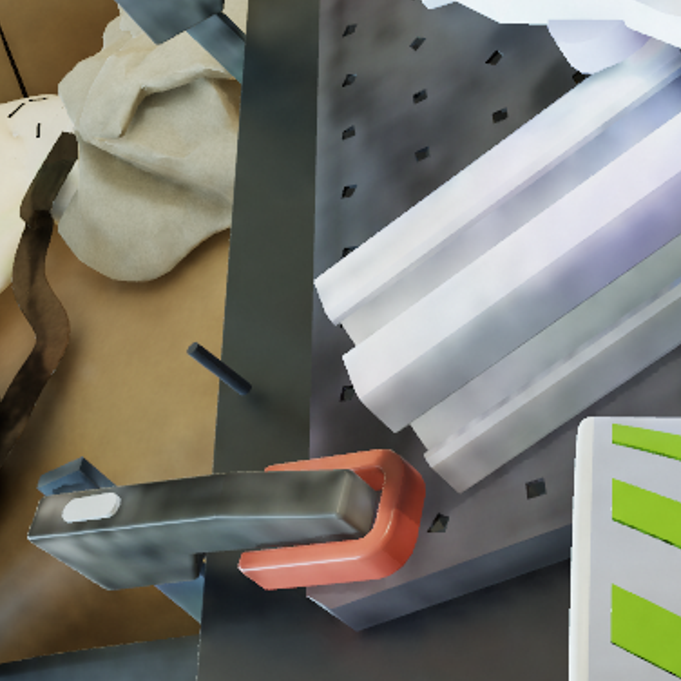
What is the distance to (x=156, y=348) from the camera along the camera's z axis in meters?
0.960

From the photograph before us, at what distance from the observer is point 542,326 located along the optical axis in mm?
293

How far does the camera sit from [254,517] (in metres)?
0.326

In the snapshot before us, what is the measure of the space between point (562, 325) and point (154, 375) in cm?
66.1

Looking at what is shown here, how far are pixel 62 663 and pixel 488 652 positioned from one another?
0.535m

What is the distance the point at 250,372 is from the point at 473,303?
0.138 meters

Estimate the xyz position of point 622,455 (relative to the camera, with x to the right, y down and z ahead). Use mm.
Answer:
(35, 14, 170)

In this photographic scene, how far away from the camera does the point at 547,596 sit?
307mm

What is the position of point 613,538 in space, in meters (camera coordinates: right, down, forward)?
(0.031, 0.023, 0.158)

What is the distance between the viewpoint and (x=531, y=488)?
31.3 centimetres

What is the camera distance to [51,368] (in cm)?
98.0

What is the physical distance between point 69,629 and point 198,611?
0.581 meters

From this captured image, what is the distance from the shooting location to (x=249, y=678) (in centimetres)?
34.6

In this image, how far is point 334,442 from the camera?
1.173 ft

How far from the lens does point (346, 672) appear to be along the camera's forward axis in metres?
0.329

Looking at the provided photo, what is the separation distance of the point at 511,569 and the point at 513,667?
0.90 inches

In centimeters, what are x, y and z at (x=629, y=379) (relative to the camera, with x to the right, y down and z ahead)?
(6.5, 0.9, 31.2)
